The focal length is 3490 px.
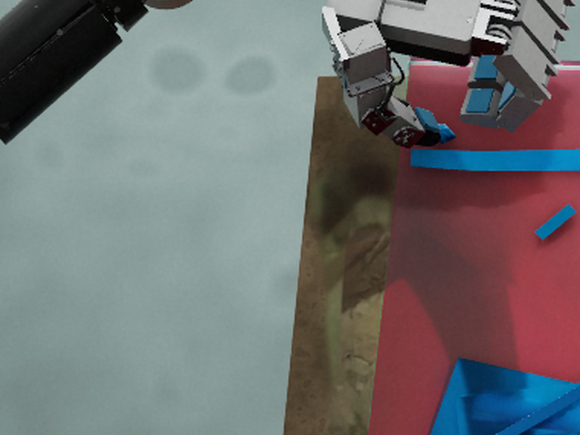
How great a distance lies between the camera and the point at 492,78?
272.1cm

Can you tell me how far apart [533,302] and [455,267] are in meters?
0.069

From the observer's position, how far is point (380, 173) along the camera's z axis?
2.746m

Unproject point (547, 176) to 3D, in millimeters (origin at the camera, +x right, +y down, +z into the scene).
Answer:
(201, -32, 2723)

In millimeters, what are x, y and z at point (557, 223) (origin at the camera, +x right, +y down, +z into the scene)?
(207, 5, 2687)

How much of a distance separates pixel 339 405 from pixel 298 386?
0.120 feet

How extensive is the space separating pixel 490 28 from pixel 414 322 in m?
0.234

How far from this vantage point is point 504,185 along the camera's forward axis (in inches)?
107.23

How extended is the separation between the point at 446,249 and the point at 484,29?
0.187m

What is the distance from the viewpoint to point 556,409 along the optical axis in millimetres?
2594

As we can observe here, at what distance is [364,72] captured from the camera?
2619 mm

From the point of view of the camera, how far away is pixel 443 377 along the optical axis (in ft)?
8.650

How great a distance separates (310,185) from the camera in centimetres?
274.9

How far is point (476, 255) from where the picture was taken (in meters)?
2.692

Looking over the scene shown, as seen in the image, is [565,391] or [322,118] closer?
[565,391]
